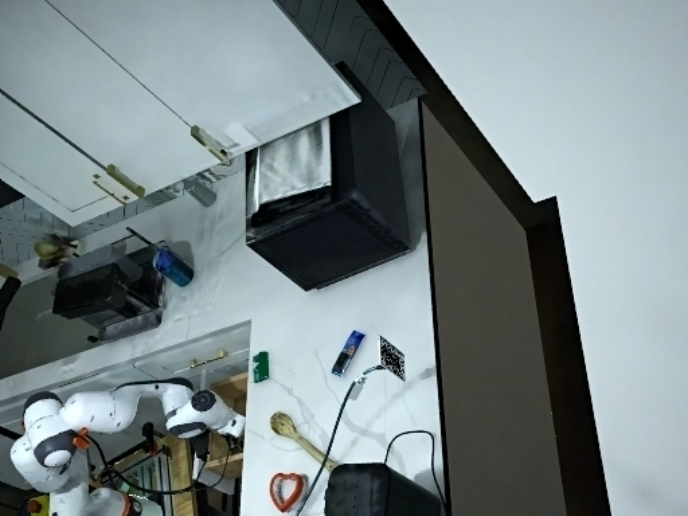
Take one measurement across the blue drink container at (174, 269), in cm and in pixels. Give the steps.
True size ≈ 15.3 cm
Endpoints: (155, 254), (190, 282)
Size in the image = √((190 - 155)² + (282 - 254)²) = 45 px
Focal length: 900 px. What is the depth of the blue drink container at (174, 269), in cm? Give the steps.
Distance = focal length · true size / size in the image = 900 · 15.3 / 45 = 306.0 cm
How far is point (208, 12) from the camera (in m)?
2.23
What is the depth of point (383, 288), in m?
2.62
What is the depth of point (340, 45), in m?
2.74
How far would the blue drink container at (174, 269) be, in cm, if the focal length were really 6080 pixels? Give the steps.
Distance = focal length · true size / size in the image = 6080 · 15.3 / 45 = 2067.2 cm
